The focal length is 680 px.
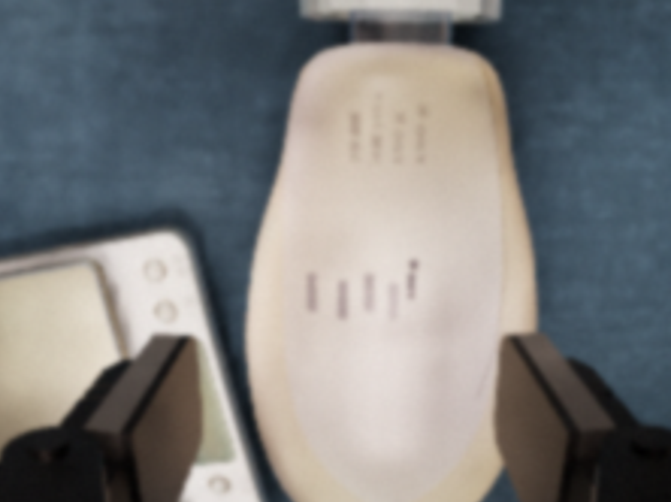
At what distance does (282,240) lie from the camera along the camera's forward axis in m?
0.150

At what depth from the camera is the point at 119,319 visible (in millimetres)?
186

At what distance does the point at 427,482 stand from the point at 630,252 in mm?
93

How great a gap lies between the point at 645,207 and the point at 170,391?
5.92 inches

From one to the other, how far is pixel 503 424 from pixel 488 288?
1.62 inches

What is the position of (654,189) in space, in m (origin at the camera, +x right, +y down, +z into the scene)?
(0.095, -0.017, 0.186)

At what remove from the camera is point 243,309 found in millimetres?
196

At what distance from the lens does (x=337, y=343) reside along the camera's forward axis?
147 millimetres

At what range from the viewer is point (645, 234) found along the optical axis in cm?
18.9

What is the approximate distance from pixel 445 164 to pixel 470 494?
0.276 ft

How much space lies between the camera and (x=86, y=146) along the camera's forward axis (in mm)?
184

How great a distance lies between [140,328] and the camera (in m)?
0.186

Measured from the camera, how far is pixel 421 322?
0.144 meters

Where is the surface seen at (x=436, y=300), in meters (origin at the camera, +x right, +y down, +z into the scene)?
(0.022, 0.011, 0.143)

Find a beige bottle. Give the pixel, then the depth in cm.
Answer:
[385, 331], 14.4 cm
